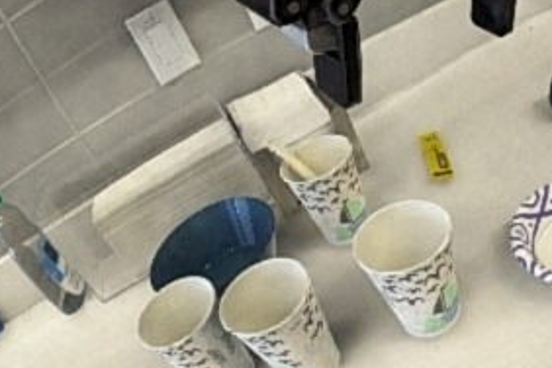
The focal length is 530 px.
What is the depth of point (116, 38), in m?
0.698
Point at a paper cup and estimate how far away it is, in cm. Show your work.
Pixel: (382, 243)
Endpoints: (398, 202), (411, 334)
Span in pixels = sqrt((411 - 398)^2 + (334 - 202)^2) = 133 px
Real span ≈ 13.0 cm
Depth = focal length * real span / span in pixels = 530 * 13.0 / 133 = 51.8 cm
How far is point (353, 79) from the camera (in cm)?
18.6
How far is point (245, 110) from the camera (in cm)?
77.9
